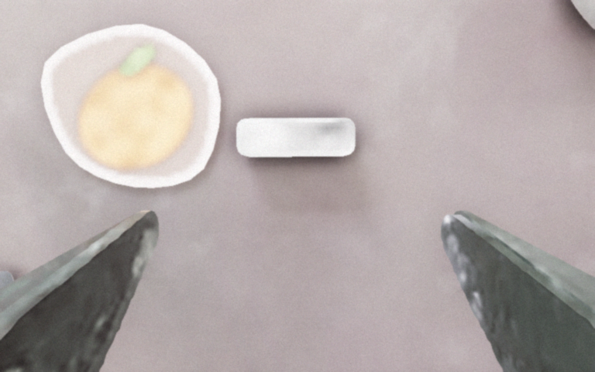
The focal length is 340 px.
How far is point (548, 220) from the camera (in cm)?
12.5
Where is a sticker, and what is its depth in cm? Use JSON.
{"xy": [138, 92], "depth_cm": 12.2}
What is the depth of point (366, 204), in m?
0.125
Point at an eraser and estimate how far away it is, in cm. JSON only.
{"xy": [253, 132], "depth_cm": 11.2}
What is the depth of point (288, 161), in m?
0.125
